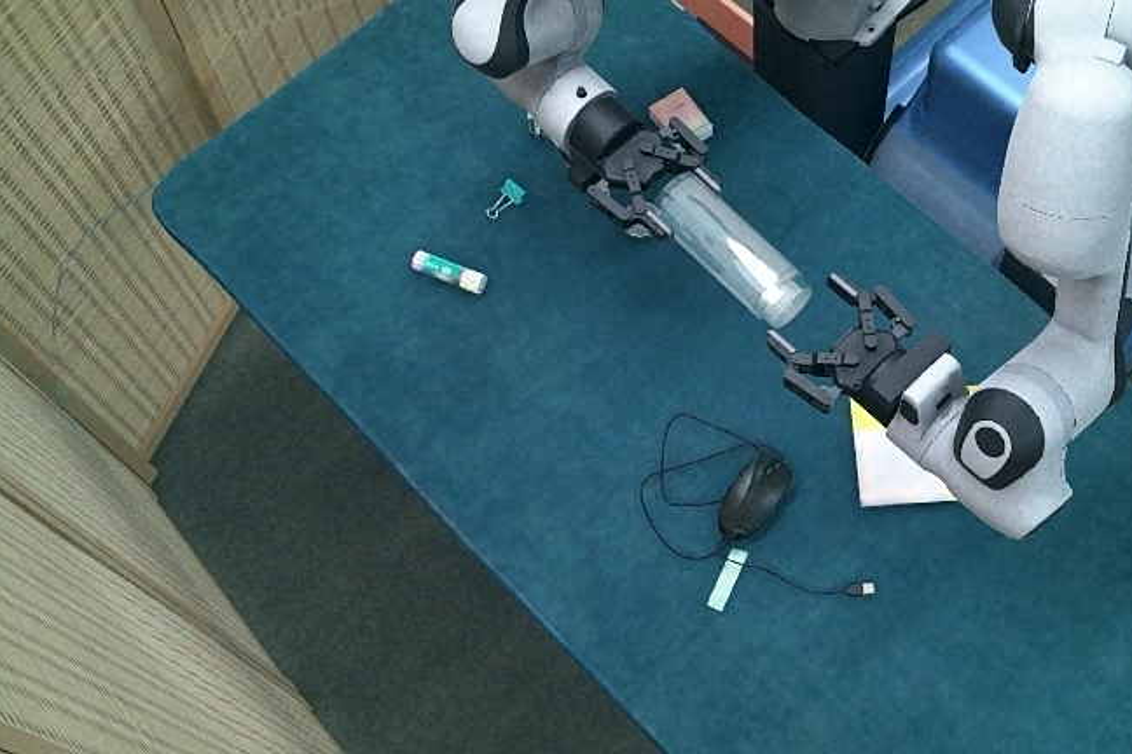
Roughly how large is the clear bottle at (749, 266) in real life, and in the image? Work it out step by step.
True size ≈ 19.8 cm
Opposite edges: (664, 187), (798, 312)
Size in the image = √((798 − 664)² + (312 − 187)²) = 183 px
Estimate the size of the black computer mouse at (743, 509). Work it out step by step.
True size ≈ 11.0 cm
Opposite edges: (724, 537), (779, 461)
Size in the image = √((779 − 724)² + (537 − 461)²) = 94 px
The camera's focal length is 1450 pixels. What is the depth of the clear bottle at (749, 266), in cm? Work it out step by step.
Depth = focal length × true size ÷ size in the image = 1450 × 19.8 ÷ 183 = 156.9 cm
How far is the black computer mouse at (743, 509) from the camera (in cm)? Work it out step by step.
Depth = focal length × true size ÷ size in the image = 1450 × 11.0 ÷ 94 = 169.7 cm
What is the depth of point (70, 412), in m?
2.265
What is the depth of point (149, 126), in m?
2.148
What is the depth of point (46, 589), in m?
1.244
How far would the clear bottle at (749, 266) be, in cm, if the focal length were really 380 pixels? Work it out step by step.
Depth = focal length × true size ÷ size in the image = 380 × 19.8 ÷ 183 = 41.1 cm
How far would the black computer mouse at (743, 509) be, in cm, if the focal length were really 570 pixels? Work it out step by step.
Depth = focal length × true size ÷ size in the image = 570 × 11.0 ÷ 94 = 66.7 cm
